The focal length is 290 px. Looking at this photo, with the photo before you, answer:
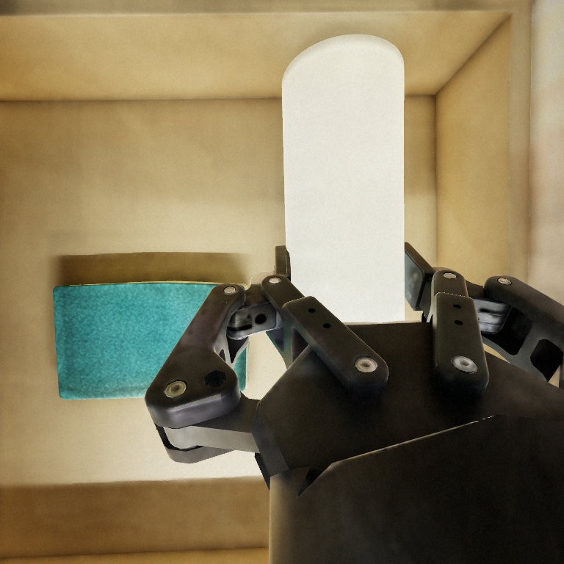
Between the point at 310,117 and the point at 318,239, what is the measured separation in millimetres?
54

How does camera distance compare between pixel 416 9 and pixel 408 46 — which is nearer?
pixel 416 9

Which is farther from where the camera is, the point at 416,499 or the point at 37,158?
the point at 37,158

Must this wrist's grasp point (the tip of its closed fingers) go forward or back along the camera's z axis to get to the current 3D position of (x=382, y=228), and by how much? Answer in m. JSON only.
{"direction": "back", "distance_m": 0.042}

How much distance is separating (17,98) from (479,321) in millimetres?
298

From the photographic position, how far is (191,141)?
0.19 m

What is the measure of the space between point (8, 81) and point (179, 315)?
173 millimetres

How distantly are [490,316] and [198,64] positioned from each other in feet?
0.64

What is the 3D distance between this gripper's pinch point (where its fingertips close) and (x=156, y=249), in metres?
0.12

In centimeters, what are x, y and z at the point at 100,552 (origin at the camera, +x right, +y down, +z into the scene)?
(-13.0, 19.5, 20.6)

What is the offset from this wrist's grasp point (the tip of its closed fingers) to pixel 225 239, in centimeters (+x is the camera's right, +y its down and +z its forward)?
(-7.3, -1.4, 2.8)

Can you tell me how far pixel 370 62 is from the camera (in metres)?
0.12

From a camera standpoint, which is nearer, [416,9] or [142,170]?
[416,9]

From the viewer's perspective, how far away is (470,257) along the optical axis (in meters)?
0.17

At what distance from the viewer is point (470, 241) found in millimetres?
164

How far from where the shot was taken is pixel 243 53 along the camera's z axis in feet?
0.50

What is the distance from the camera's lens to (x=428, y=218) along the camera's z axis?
7.83 inches

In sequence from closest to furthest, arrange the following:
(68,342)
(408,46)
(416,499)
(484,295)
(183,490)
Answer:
1. (416,499)
2. (484,295)
3. (408,46)
4. (68,342)
5. (183,490)

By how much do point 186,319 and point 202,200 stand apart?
0.08 meters

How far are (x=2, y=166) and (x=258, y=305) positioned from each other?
212mm

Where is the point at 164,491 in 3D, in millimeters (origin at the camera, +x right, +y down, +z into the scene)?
(-84, 150, 205)

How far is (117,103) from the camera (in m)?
0.19

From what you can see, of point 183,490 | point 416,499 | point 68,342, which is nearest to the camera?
point 416,499

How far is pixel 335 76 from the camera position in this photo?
122 millimetres

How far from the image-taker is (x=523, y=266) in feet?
0.45

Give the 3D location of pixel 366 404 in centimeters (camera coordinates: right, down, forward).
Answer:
(2.1, 3.0, 7.1)

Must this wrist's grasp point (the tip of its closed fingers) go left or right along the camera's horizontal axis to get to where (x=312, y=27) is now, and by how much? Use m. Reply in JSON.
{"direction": "left", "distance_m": 0.019}
